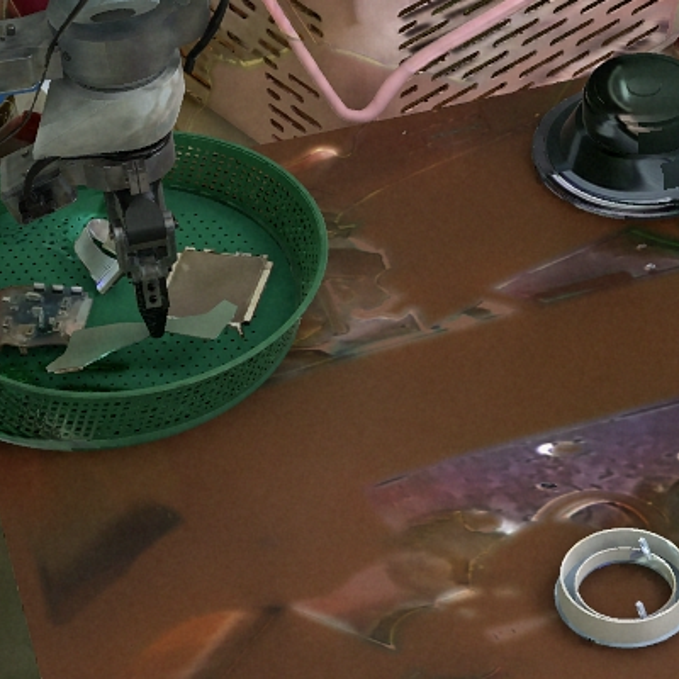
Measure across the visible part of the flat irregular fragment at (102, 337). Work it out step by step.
Real size ≈ 6.2 cm
Opposite edges: (52, 361), (137, 322)
Size in pixels = √((137 − 52)² + (361 − 322)²) = 94 px
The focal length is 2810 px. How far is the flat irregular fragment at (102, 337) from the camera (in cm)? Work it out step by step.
Depth = focal length × real size / size in pixels = 2810 × 6.2 / 94 = 185.3 cm
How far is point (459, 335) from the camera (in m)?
1.845
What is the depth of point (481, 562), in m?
1.690
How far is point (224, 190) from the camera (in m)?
1.951
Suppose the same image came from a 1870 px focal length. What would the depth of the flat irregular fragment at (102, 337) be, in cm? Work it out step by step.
Depth = focal length × real size / size in pixels = 1870 × 6.2 / 94 = 123.3 cm
